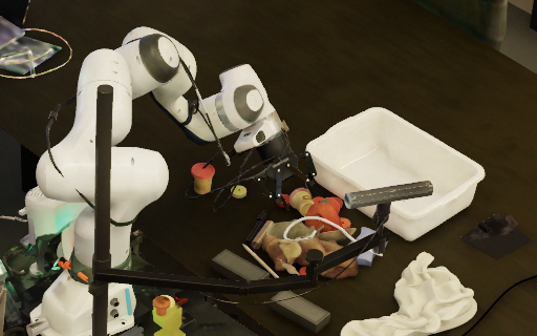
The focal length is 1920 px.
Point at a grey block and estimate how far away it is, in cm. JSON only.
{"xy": [315, 324], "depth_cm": 411.0}
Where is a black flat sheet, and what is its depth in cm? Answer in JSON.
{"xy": [502, 233], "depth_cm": 443.6}
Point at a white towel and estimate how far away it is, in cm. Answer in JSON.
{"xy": [446, 298], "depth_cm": 418.4}
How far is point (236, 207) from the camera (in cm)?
446.3
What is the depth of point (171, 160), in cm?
459.4
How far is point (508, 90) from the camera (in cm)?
490.6
